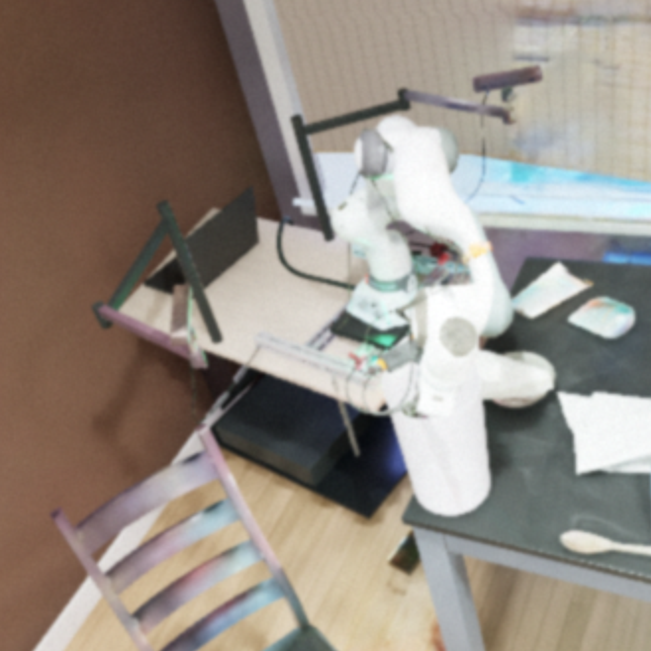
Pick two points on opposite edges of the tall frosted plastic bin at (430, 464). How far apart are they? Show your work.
Physical span ~ 16.6 cm
Edge pixels: (404, 457), (484, 433)
Span in the image = sqrt((484 - 404)**2 + (457 - 433)**2) = 84 px
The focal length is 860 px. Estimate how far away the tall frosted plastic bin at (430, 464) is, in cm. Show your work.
Distance from the camera = focal length * physical span / span in the image = 860 * 16.6 / 84 = 170.0 cm
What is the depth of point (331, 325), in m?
2.328
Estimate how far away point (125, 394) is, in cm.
284.3
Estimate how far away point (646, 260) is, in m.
2.763
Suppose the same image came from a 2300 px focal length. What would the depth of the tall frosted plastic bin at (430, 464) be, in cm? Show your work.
Distance from the camera = focal length * physical span / span in the image = 2300 * 16.6 / 84 = 454.5 cm
